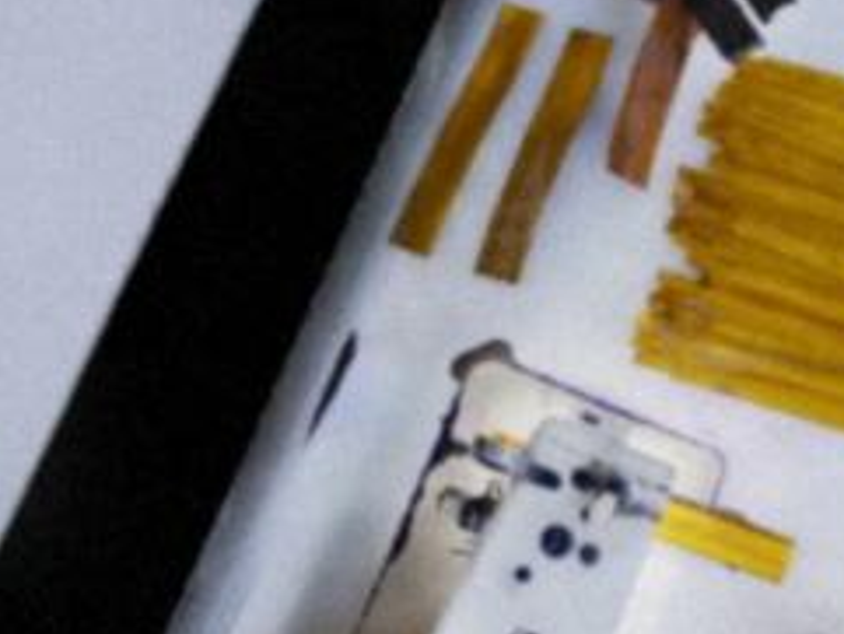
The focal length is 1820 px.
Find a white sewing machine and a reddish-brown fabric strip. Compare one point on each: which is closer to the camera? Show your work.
White sewing machine: pixel (544, 597), depth ≈ 100.9 cm
Reddish-brown fabric strip: pixel (632, 148), depth ≈ 124.6 cm
Compare the depths: 100.9 < 124.6
Answer: white sewing machine
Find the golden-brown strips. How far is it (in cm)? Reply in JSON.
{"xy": [726, 352], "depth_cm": 126.5}
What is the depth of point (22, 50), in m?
1.638
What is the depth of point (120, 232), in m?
1.604
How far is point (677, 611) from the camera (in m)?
1.238
